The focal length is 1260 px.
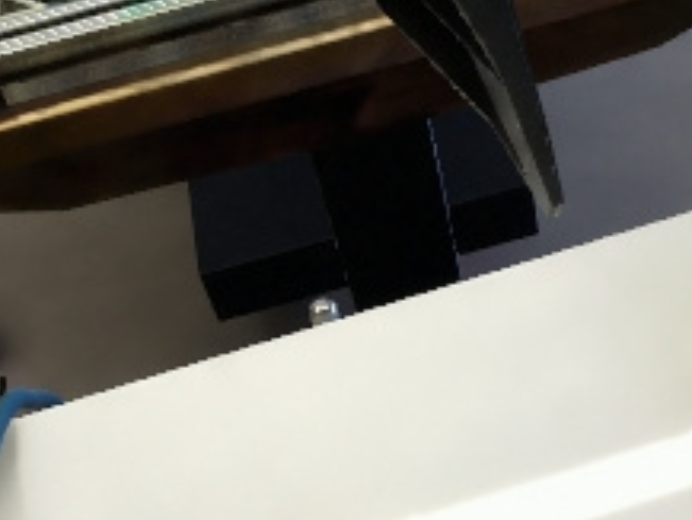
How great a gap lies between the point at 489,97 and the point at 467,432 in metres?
0.16

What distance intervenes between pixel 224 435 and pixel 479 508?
0.10 m

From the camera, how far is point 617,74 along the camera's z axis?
1845 mm

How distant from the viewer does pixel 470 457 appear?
16.98 inches

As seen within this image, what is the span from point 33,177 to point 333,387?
1.296 feet

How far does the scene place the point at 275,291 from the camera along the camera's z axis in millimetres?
1509

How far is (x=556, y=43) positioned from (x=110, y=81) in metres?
0.28

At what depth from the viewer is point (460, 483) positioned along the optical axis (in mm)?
426

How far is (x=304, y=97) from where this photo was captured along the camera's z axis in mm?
794

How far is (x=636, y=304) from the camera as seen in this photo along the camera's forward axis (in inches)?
18.11

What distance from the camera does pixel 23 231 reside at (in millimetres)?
1868

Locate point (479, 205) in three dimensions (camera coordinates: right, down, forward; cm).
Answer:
(15.6, -6.4, 146.7)

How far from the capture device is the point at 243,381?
47.3 cm

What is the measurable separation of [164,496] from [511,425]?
12.1 cm

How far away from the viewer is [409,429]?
1.457ft

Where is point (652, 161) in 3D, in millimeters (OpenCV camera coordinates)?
(420, -135, 1713)

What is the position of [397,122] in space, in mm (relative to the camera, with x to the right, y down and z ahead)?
(34, -90, 823)
